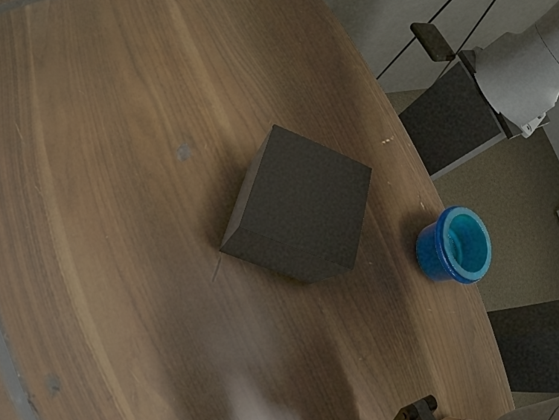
The distance between the lens and the black box at x=291, y=185 is 26.0 centimetres.
The blue bowl at x=437, y=255 appears at a camera distance of 33.8 centimetres.
Depth-wise, pixel x=428, y=339 exceeds pixel x=170, y=310 by 7.1 centimetres.
The depth at pixel x=101, y=289 is 26.2 centimetres.
The estimated depth of pixel x=496, y=88 from the camera is 50.3 centimetres.
